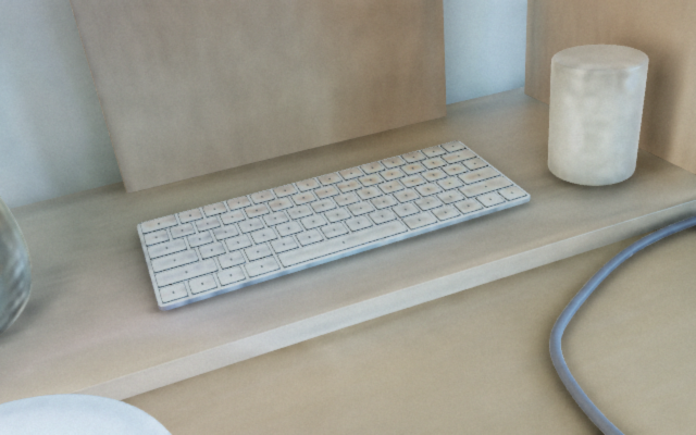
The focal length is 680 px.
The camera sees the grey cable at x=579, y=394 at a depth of thirty-five centimetres.
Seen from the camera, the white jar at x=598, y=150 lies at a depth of fifty centimetres.
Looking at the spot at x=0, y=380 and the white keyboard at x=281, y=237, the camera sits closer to the spot at x=0, y=380.
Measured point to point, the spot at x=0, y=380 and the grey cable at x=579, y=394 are thirty-two centimetres apart.
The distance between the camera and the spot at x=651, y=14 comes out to fifty-one centimetres.
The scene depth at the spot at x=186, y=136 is fifty-seven centimetres.
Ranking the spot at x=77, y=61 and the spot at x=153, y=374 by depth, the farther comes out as the spot at x=77, y=61.
